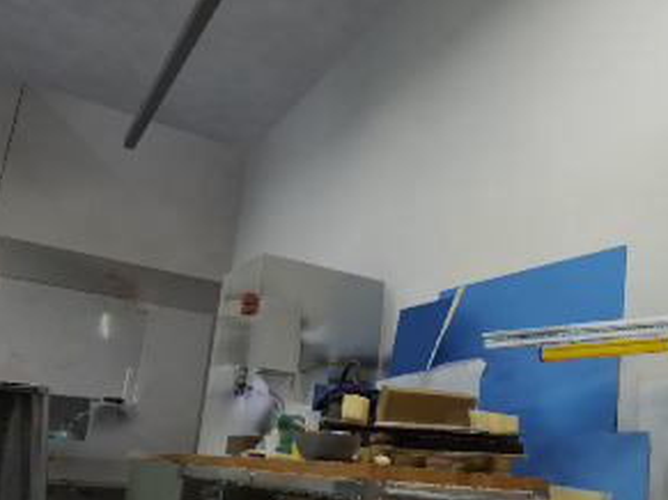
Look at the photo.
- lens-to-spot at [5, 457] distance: 4.5ft
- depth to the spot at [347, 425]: 5.0ft
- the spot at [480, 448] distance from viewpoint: 5.2ft
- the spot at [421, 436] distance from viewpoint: 5.1ft
